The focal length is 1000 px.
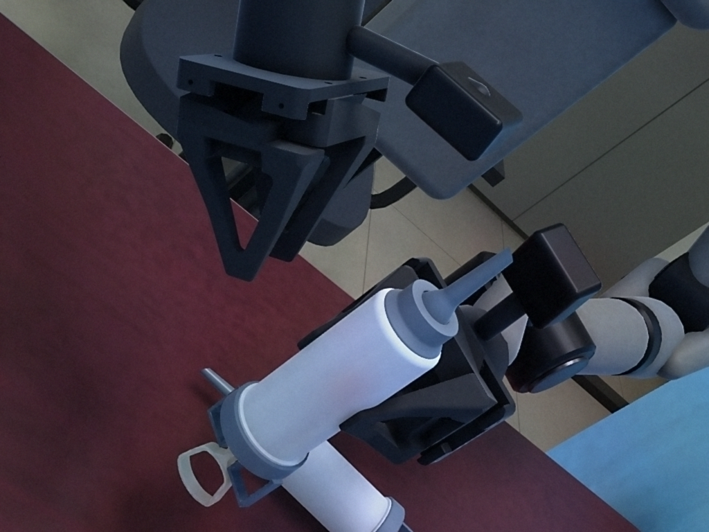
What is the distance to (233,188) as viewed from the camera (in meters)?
1.112

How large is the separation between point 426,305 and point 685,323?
19.33 inches

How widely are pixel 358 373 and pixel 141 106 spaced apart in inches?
74.30

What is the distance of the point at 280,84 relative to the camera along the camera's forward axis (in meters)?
0.422

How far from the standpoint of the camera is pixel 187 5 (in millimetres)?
1601

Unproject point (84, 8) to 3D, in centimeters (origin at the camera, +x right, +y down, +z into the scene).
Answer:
(-61.7, -58.9, 230.0)

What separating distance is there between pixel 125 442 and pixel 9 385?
3.23 inches

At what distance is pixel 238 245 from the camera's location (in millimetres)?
482

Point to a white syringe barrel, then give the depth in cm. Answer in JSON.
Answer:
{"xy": [278, 404], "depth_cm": 48.9}

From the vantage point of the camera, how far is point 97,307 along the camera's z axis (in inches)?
26.62

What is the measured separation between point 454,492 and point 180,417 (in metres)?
0.298

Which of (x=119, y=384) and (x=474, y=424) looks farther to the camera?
(x=119, y=384)

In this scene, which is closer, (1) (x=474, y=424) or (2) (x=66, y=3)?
(1) (x=474, y=424)

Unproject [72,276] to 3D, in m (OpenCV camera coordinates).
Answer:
(-0.190, 0.007, 0.675)

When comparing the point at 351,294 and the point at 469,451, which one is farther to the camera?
the point at 351,294

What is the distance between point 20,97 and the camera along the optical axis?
74.1cm

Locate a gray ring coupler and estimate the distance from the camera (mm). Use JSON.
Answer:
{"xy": [399, 314], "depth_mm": 457}

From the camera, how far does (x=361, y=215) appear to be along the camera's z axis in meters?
1.635

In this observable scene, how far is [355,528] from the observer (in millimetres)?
692
